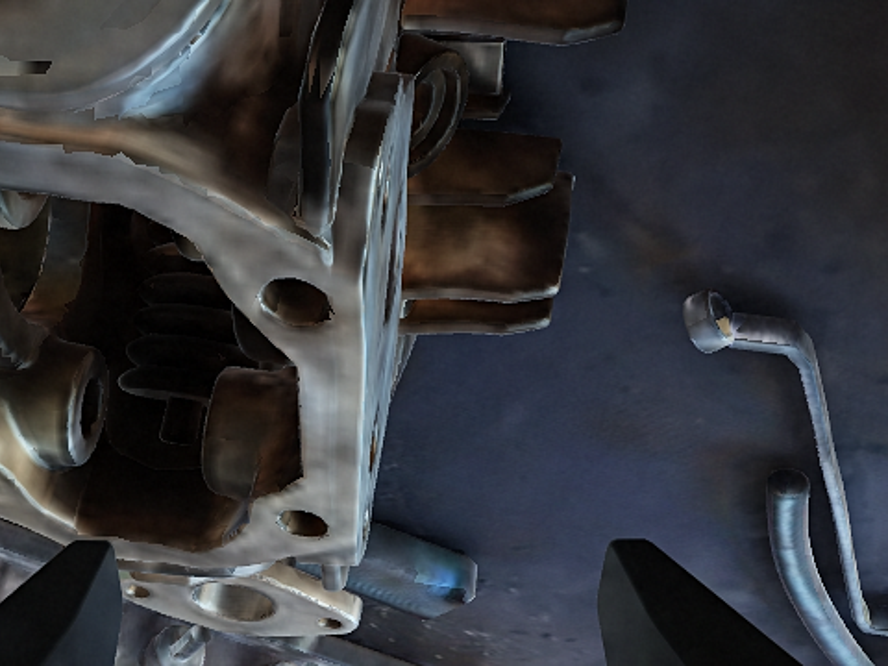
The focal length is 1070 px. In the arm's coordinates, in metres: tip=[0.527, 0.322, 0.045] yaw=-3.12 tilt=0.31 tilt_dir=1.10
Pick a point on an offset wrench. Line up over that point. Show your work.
Offset wrench: at (715, 324)
Going straight down, the gripper lands at: (438, 56)
Error right in the picture: about 0.062 m
Error up in the picture: about -0.070 m
Picture right, in the arm's axes = (cos(yaw), sin(yaw)) = (cos(-3.12), sin(-3.12)) = (-1.000, -0.022)
Picture up, in the arm's axes = (-sin(yaw), cos(yaw)) = (0.022, -1.000)
Move = error right * picture right + error up * picture up = 0.062 * (-1.000, -0.022) + (-0.070) * (0.022, -1.000) = (-0.064, 0.069) m
New position = tip + move = (0.527, 0.322) + (-0.064, 0.069) = (0.463, 0.391) m
Distance to move = sqrt((-0.064)^2 + 0.069^2) = 0.094 m
Lined up before moving (within 0.02 m)? 0.094 >= 0.02, so no
